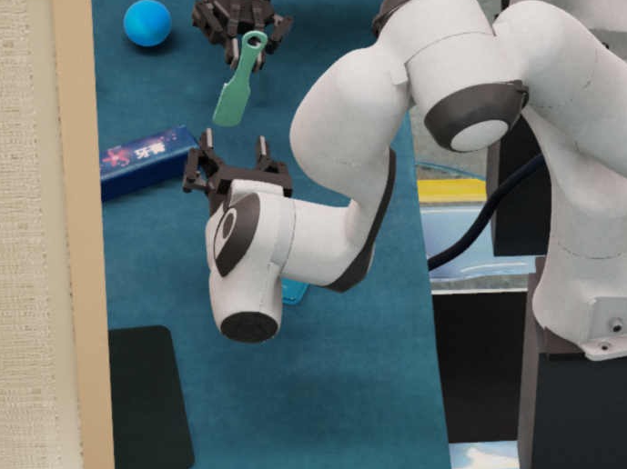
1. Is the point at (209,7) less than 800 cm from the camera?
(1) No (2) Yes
2
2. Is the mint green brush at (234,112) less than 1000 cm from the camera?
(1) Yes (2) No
1
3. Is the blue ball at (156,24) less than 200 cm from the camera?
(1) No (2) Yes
1
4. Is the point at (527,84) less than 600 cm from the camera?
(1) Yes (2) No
1
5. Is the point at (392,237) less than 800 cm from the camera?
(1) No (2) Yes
2
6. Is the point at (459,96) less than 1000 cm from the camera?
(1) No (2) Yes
2
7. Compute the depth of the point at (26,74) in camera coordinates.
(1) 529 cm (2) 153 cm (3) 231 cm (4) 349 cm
4
